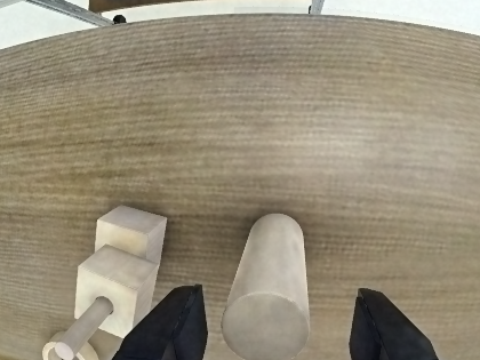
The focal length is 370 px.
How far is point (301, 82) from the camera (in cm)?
17.8
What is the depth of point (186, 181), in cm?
19.4
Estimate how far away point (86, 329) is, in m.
0.130
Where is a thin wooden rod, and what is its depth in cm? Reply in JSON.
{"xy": [98, 310], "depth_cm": 14.2}
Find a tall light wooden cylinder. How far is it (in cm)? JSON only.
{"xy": [278, 335], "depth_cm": 11.8}
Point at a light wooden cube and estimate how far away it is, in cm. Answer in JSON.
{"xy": [149, 237], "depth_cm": 17.3}
